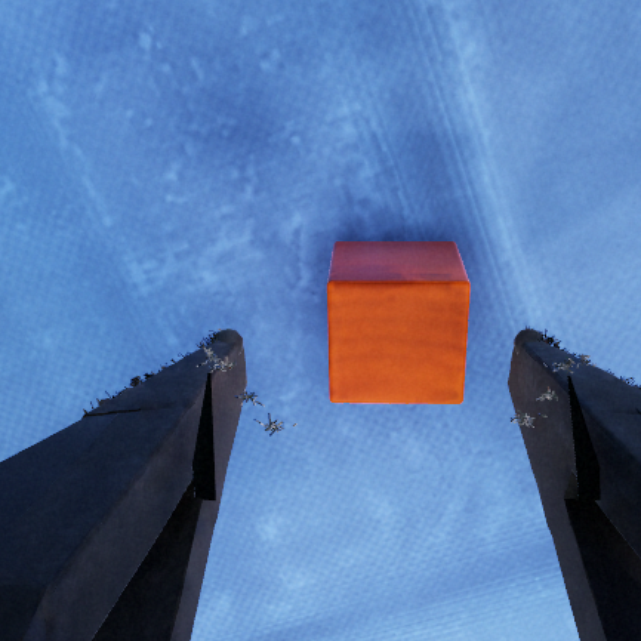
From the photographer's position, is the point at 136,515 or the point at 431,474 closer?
the point at 136,515

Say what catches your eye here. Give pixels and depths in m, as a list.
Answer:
- orange block (376, 356): 0.132 m

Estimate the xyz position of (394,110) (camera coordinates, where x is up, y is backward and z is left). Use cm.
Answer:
(4.1, -13.9, -1.4)

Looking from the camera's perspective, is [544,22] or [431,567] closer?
[544,22]

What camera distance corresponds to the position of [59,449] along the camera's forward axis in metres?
0.088

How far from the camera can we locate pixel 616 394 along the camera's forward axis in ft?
0.330

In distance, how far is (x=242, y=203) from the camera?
148mm

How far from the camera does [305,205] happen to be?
0.147 m

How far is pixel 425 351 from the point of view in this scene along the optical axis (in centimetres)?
13.1

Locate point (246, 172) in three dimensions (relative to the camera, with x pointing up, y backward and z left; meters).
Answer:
(0.030, -0.146, 0.015)

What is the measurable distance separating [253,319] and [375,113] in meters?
0.051

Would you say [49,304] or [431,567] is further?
[431,567]

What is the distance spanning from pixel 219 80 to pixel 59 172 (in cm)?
3.8

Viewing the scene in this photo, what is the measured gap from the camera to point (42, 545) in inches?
2.70

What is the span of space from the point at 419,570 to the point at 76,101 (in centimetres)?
13.5

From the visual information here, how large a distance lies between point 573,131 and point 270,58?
0.196ft

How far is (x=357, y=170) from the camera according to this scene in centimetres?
14.4

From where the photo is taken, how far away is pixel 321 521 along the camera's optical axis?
0.587 ft
